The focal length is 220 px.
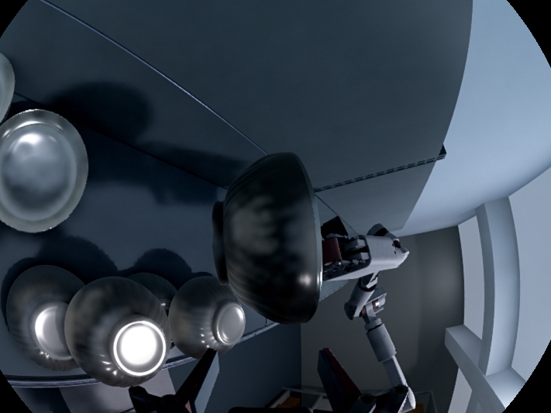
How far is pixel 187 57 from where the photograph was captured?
147 mm

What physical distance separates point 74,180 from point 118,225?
3.49 inches

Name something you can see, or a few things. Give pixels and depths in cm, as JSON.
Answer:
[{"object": "steel bowl", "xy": [126, 353], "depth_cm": 11.5}, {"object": "grey slotted shelf post", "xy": [443, 152], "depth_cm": 35.4}]

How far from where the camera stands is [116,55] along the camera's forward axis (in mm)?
120

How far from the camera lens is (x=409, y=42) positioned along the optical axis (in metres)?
0.135

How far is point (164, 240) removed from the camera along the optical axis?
0.282 meters

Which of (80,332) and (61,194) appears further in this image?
(61,194)

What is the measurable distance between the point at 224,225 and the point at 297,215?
4.3 cm

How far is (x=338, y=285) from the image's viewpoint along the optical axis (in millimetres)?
1181

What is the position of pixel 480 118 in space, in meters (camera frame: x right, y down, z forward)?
(0.489, -0.205, 0.320)

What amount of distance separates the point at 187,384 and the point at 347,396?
85 millimetres

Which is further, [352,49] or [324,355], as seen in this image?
[352,49]

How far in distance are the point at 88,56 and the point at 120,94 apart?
5.9 cm

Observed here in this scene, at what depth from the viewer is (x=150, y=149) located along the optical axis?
0.269 metres

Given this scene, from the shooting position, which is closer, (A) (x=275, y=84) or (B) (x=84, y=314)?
(B) (x=84, y=314)

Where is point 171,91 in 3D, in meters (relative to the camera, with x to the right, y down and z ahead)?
(-0.104, -0.117, 0.180)

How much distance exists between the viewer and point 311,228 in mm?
92

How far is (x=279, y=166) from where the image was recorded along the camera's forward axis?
110mm
